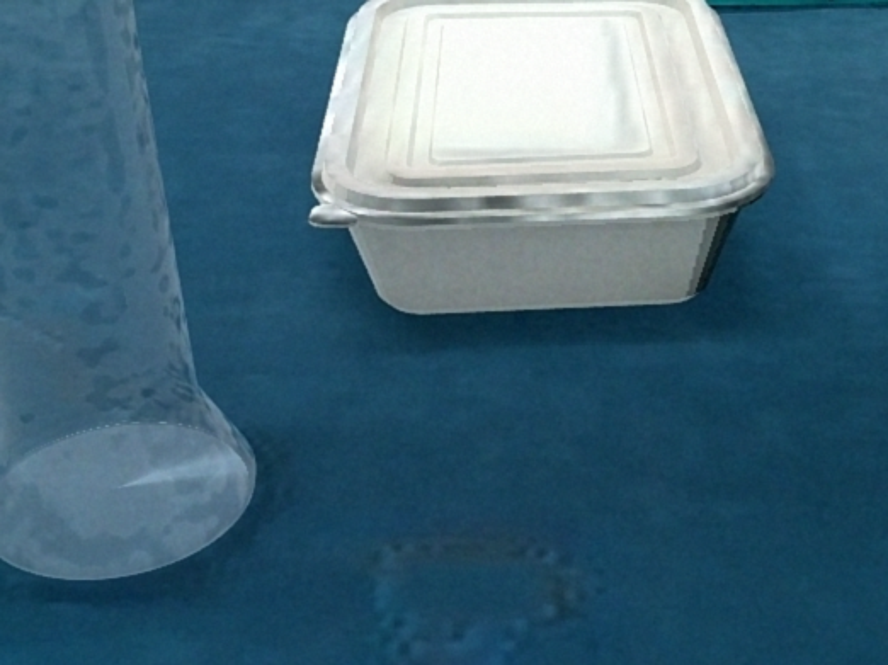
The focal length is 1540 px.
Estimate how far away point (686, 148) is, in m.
0.439
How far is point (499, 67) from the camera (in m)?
0.496
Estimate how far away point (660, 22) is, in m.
0.530
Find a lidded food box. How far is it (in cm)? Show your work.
Location: (569, 272)
Edges: (369, 272), (724, 248)
Size in pixels = √((724 - 369)² + (272 - 248)²) = 356 px
Actual size ≈ 10.0 cm
Depth = focal length × actual size / size in pixels = 1540 × 10.0 / 356 = 43.3 cm
